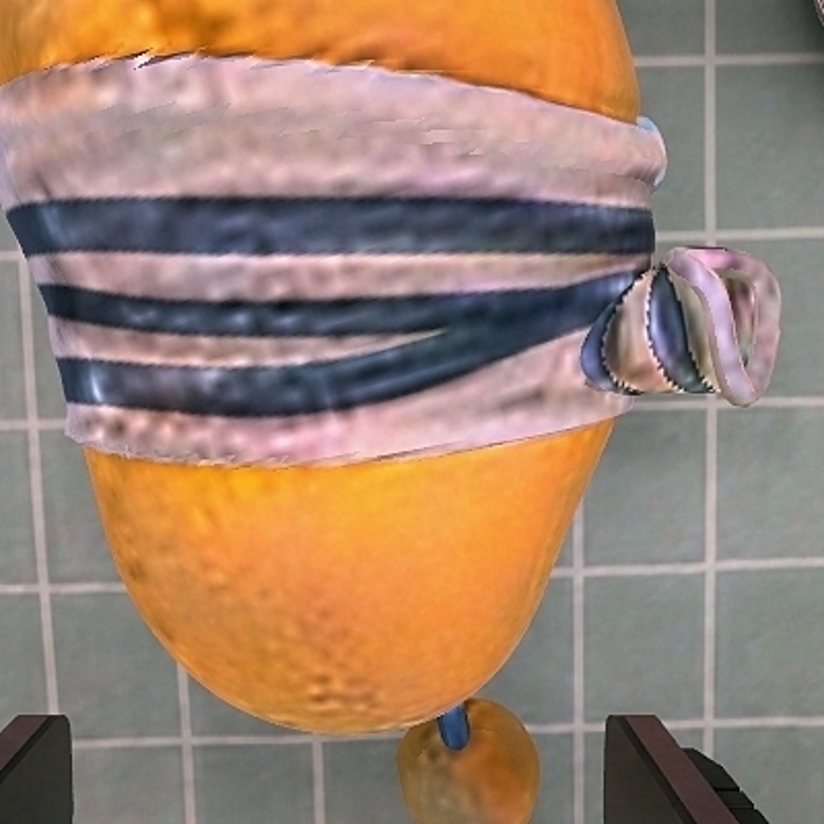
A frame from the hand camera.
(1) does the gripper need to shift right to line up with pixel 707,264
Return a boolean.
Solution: True
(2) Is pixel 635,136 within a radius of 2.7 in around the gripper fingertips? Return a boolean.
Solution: False
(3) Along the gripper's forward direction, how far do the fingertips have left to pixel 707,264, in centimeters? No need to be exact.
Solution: Pixel 707,264: 2 cm.
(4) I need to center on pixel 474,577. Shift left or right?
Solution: From what I can see, right.
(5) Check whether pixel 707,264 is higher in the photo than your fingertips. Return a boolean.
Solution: True.
